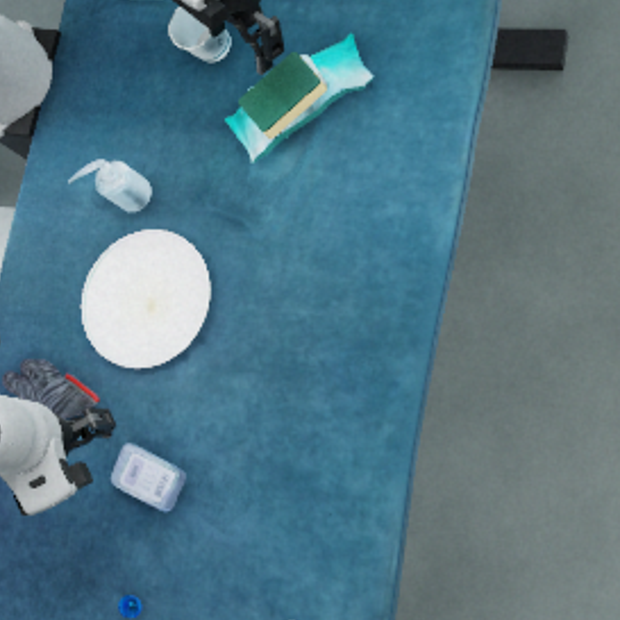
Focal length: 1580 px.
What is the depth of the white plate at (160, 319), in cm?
224.1
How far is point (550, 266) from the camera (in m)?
2.74
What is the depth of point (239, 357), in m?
2.15
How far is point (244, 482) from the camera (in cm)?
210.8
